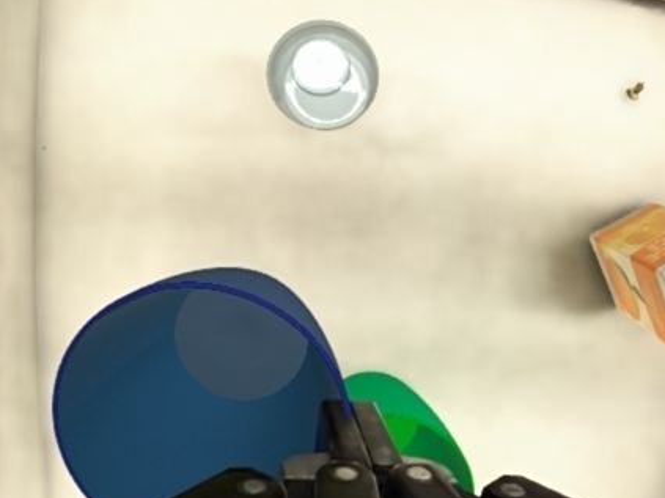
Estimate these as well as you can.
### Work out whether the point at (291, 258) or the small clear bottle at (330, 88) is the more distant one.
point at (291, 258)

### Give me the depth of the point at (516, 407). Report lengths in inches. Number only.
12.7

### 5.8 in: is the point at (352, 497) farther than that from the camera?
no

